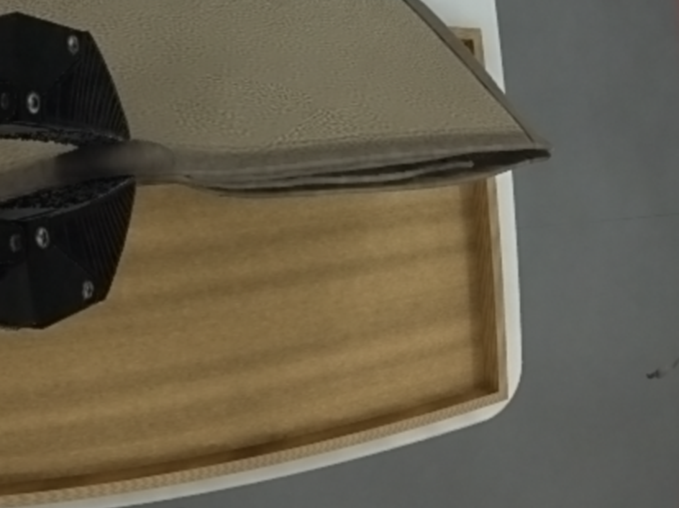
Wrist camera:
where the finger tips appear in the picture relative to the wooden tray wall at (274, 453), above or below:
above
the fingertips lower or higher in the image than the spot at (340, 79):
lower
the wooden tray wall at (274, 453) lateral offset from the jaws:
2 cm to the right
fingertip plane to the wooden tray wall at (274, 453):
13 cm
